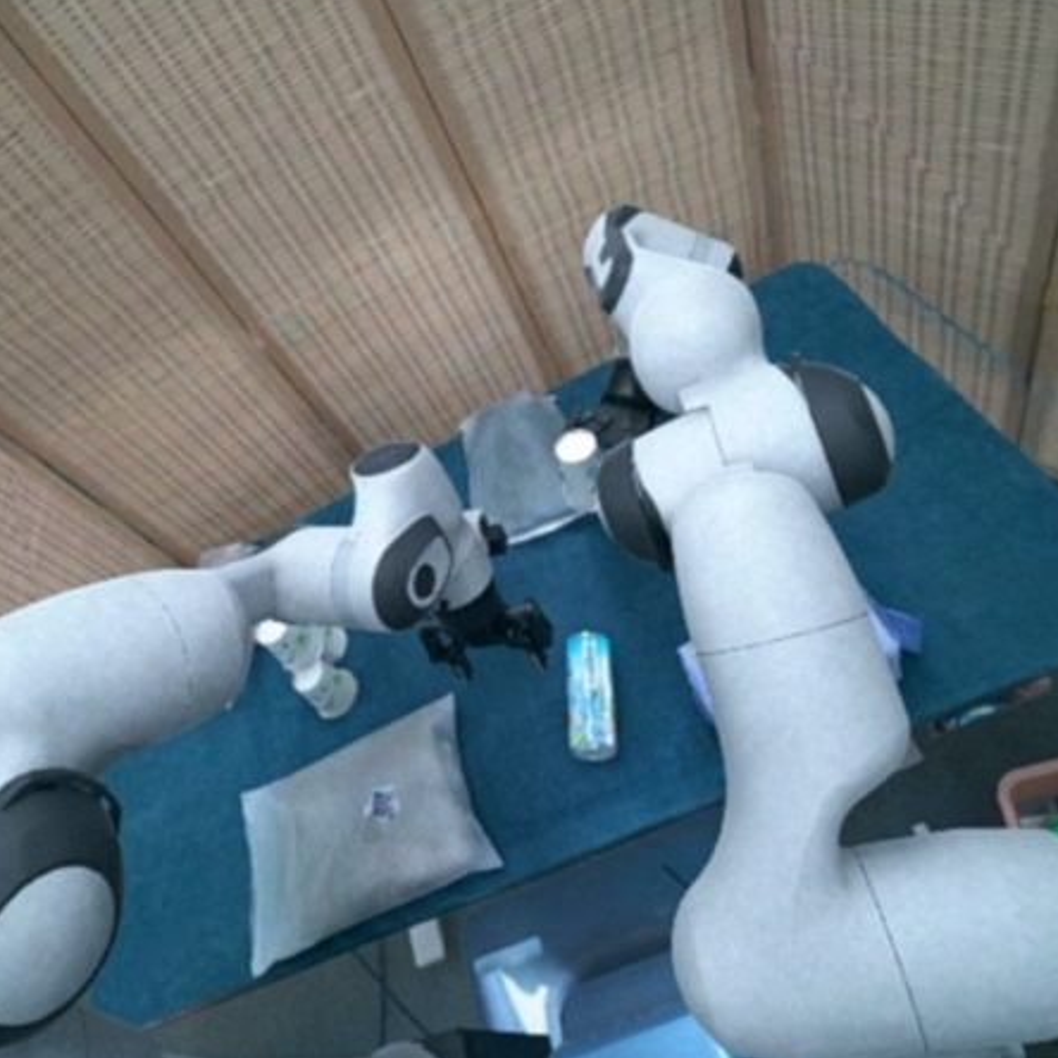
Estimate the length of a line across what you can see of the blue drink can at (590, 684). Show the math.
True span ≈ 15.5 cm
Edge pixels: (589, 631), (593, 759)
Apparent span = √((593 - 589)² + (759 - 631)²) = 128 px
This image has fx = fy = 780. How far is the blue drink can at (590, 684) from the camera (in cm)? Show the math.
Distance = focal length · true span / apparent span = 780 · 15.5 / 128 = 94.5 cm
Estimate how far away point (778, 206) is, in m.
1.511
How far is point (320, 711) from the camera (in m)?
1.148
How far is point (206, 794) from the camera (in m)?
1.164
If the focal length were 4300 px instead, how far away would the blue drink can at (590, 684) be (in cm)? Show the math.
Distance = focal length · true span / apparent span = 4300 · 15.5 / 128 = 520.7 cm
